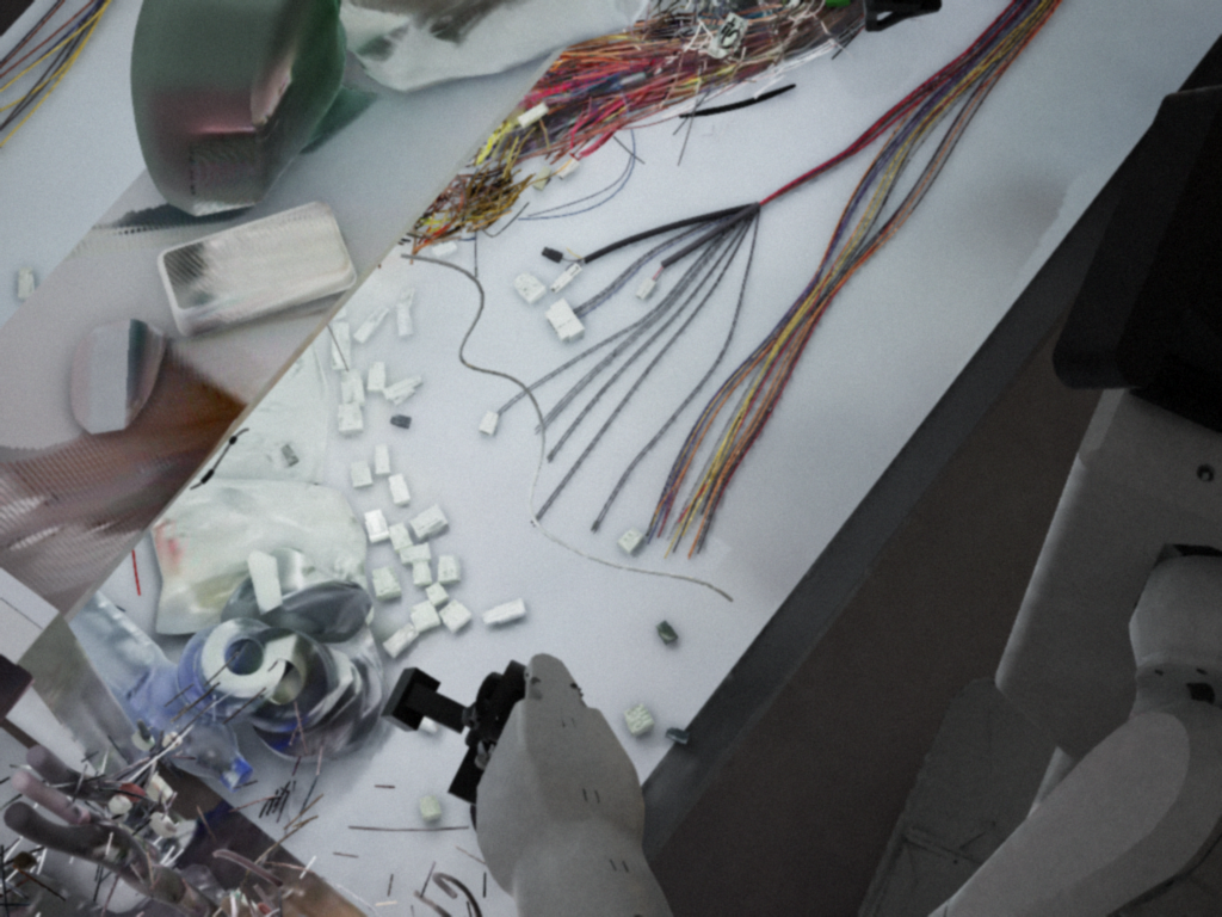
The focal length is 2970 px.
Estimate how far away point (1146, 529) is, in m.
1.59
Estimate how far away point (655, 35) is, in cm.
263.7
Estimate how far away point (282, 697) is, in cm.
239.4
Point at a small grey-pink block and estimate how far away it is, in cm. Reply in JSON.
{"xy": [130, 359], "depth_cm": 213.4}
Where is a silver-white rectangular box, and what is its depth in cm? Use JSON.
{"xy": [241, 279], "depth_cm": 214.8}
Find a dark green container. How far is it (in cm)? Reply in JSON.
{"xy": [240, 109], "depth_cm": 210.0}
